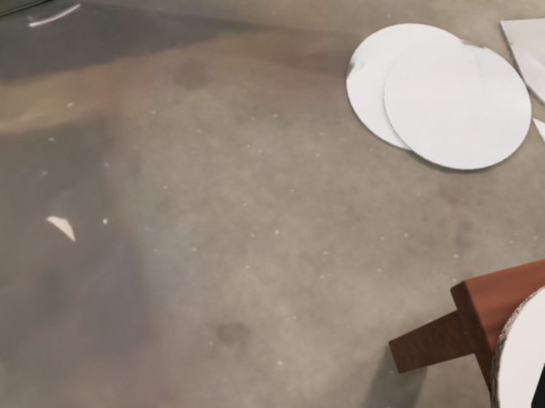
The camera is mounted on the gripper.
> Is the spot at (x=511, y=366) inside 37 inches of the manipulator's finger tips? Answer in JSON.
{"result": true}
> The gripper needs to line up with the spot at (x=517, y=397); what side-to-side move does that take? In inches, please. Answer in JSON. Positive means left.
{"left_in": -8.7}
> My hand camera: how far up or down to the spot at (x=517, y=397) from my aim? In inches, please. Answer in JSON. Count up as positive.
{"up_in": -11.4}
> Report the distance the spot at (x=517, y=397) lies ahead of the fingertips along the gripper's heading. In inches, please. Answer in JSON.
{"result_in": 10.4}
